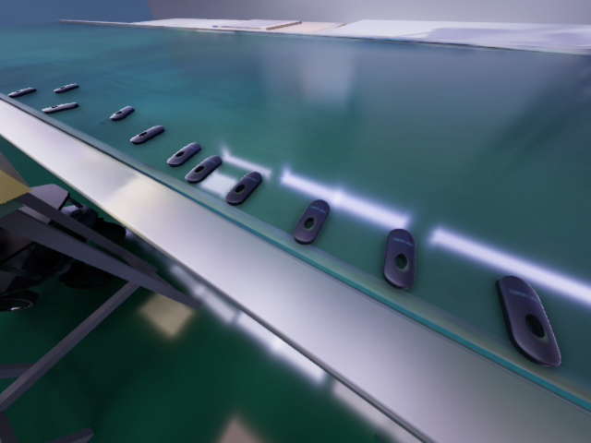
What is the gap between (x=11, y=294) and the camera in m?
0.780

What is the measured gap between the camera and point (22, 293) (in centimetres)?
80.8

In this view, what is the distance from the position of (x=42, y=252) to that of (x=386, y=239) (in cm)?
135.3

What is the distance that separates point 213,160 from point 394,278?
0.246m

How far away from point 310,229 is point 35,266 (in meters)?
1.256

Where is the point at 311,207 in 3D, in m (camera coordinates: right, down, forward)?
(0.017, -0.015, 0.178)

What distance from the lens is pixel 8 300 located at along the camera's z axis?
0.787 m

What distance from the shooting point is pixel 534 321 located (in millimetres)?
116

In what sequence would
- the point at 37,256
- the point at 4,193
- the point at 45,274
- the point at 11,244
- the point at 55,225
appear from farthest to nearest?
1. the point at 55,225
2. the point at 37,256
3. the point at 45,274
4. the point at 11,244
5. the point at 4,193

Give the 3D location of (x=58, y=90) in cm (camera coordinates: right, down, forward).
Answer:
(-58.5, -32.3, 42.7)

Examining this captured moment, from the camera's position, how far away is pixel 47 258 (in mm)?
729

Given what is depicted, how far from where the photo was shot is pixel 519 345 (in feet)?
0.355

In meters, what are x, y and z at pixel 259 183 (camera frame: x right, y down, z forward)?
(-0.043, -0.047, 0.210)

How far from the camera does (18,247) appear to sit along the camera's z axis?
61.9cm

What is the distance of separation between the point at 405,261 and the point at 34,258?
1.367m

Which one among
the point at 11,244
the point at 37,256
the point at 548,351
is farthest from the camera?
the point at 37,256

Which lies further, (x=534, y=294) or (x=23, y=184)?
(x=23, y=184)

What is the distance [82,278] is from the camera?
2.714 ft

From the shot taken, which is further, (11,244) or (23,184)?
(11,244)

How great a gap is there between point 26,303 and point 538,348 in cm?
166.0

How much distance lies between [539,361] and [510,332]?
15mm

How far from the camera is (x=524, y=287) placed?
127 millimetres
